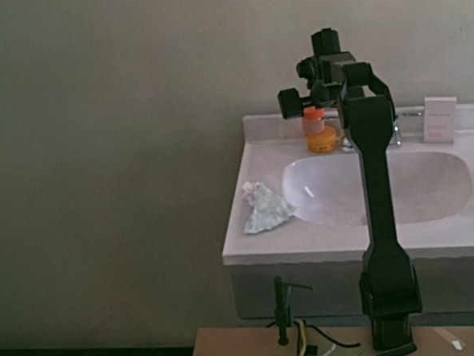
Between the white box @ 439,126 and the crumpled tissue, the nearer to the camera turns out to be the crumpled tissue.
